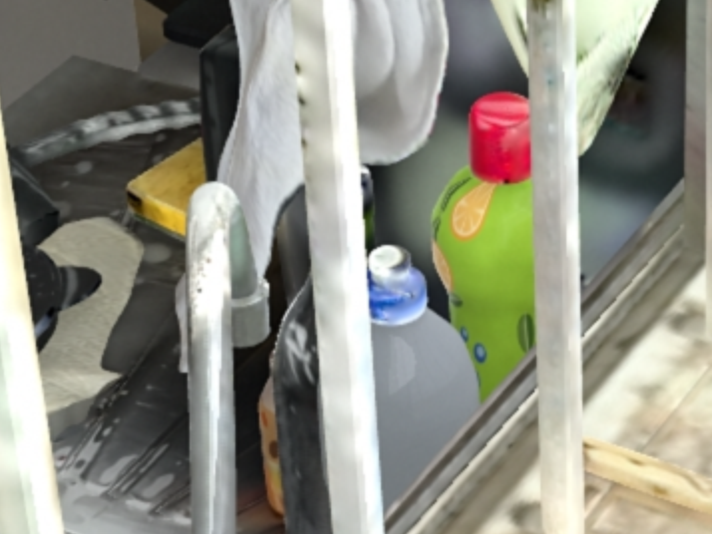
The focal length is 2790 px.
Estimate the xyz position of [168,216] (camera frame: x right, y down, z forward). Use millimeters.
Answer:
(-104, -28, 1547)

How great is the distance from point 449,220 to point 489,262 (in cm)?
2.5

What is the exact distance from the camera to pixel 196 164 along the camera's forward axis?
5.176ft

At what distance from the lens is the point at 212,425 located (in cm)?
94.7

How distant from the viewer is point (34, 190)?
5.165ft

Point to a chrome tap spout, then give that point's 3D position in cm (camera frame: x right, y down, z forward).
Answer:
[212, 275], at (-4.9, 0.3, 95.8)

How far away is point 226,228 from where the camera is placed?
3.189 ft

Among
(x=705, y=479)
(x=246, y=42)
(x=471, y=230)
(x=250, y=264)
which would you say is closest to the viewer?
(x=705, y=479)

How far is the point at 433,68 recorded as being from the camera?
1157mm

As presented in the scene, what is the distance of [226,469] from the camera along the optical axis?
0.95m

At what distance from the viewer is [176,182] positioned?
1564mm

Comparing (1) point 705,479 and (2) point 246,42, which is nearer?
(1) point 705,479

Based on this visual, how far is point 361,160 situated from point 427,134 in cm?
3.7

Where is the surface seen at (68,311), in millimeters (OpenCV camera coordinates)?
(-153, 24, 1486)

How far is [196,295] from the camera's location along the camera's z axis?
3.135ft

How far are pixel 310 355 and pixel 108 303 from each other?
30.3 cm

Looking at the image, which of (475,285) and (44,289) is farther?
(44,289)

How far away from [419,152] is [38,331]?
0.912ft
